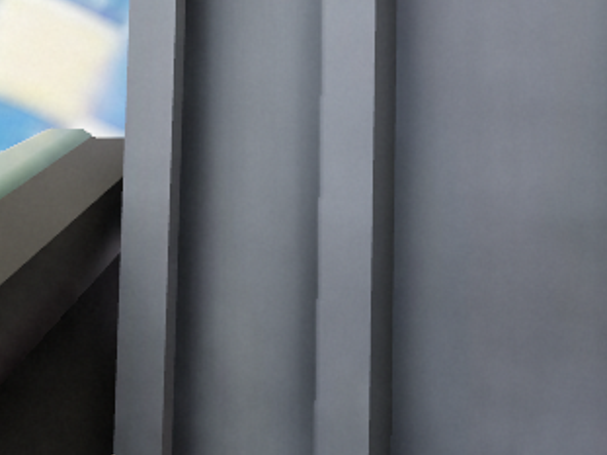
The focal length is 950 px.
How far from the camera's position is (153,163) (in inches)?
2.89

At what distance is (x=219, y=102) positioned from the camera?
0.254 ft

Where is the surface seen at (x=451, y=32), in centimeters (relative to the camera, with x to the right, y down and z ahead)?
(1.1, -1.5, 7.0)

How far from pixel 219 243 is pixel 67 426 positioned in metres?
0.018

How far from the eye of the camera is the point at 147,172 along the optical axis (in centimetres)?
7.3

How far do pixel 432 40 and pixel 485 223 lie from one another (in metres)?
0.015

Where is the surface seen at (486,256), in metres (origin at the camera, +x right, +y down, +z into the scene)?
(0.013, 0.002, 0.067)

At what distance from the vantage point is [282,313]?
73mm

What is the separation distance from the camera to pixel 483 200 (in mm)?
68

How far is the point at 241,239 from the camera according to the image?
75mm

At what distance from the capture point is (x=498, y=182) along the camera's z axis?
6.8cm

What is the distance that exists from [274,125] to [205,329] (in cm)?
1.7

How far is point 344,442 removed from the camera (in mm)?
65

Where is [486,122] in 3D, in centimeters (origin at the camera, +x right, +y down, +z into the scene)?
(1.3, -0.8, 6.9)

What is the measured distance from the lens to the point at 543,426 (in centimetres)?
6.5

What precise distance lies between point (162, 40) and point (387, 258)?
0.078 ft
